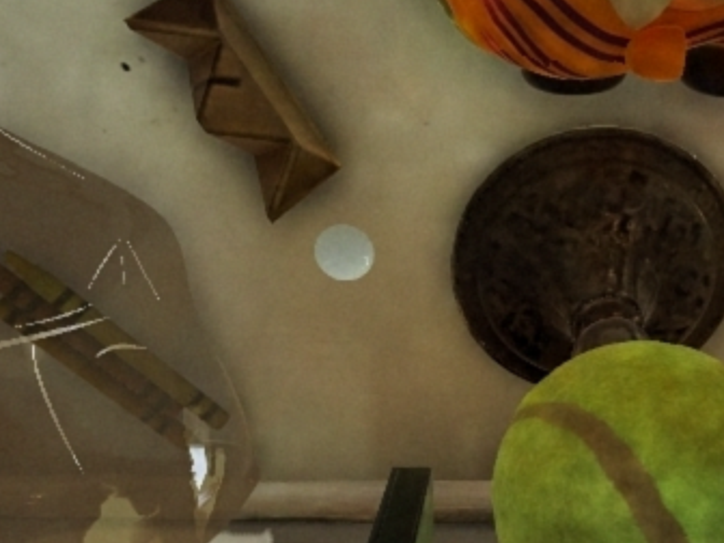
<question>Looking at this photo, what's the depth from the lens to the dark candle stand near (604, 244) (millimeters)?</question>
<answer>248 mm from the camera.</answer>
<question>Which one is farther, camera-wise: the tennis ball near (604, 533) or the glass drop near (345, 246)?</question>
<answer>It would be the glass drop.</answer>
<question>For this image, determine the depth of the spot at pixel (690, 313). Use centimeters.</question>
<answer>26.2 cm, roughly.</answer>
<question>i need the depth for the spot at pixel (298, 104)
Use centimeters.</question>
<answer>Its depth is about 26.5 cm.</answer>
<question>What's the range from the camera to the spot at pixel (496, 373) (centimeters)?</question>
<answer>29.7 cm, roughly.</answer>
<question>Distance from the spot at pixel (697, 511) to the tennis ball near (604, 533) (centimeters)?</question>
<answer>approx 1.7 cm</answer>
